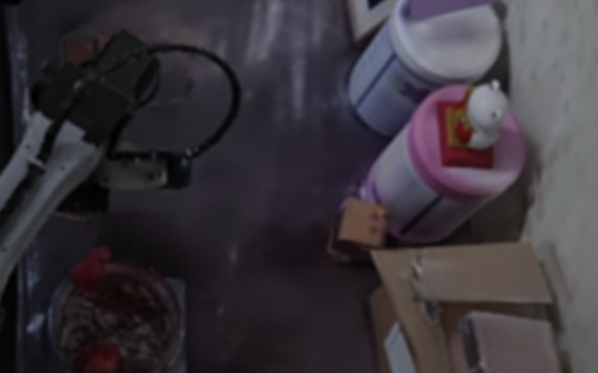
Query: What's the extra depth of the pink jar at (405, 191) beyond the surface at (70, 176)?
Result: 0.37m
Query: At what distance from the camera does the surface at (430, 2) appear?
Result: 1.39m
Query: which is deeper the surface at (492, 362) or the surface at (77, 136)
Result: the surface at (492, 362)
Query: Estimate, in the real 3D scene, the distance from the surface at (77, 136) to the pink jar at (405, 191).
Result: 0.48m
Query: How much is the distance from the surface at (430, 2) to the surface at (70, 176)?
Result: 0.55m
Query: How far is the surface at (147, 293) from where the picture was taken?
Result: 1.31m
